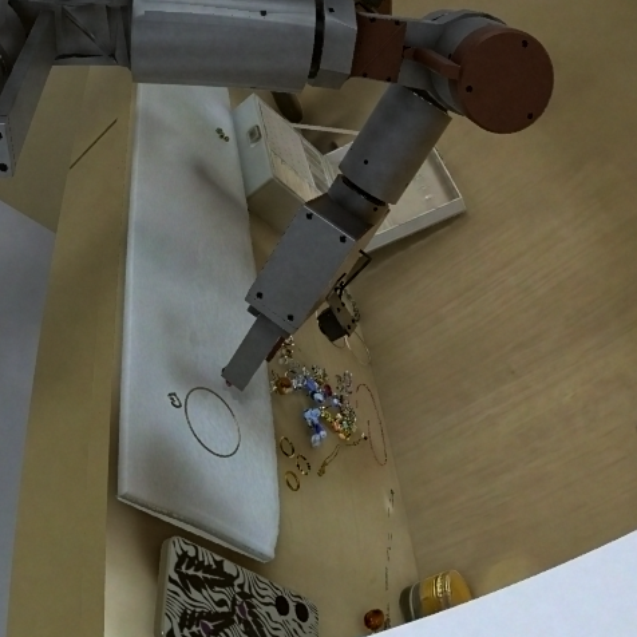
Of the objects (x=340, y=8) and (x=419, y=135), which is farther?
(x=419, y=135)

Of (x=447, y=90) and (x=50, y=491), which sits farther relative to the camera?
(x=50, y=491)

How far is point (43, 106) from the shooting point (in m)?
1.383

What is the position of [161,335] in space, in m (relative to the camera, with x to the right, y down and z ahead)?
(-0.127, 0.013, 0.513)

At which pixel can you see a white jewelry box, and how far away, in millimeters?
[293,169], 888 millimeters

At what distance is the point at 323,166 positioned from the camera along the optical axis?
3.380 ft

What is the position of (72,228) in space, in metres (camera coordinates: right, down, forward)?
(-0.271, -0.103, 0.680)

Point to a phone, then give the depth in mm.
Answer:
(252,626), 421 mm

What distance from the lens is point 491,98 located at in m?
0.365

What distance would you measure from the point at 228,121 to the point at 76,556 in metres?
0.703

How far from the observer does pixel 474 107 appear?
14.42 inches

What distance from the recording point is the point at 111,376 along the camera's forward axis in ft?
1.499

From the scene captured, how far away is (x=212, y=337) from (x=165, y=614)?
0.269m

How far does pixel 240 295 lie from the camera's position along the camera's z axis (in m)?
0.661

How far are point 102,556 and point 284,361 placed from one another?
339mm

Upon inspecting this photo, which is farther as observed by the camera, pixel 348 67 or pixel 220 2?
pixel 348 67

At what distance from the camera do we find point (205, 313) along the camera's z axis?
23.10 inches

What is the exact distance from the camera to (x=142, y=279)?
534 millimetres

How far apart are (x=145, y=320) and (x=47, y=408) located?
12.2 centimetres

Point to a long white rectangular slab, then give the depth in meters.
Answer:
(193,201), 0.691 meters
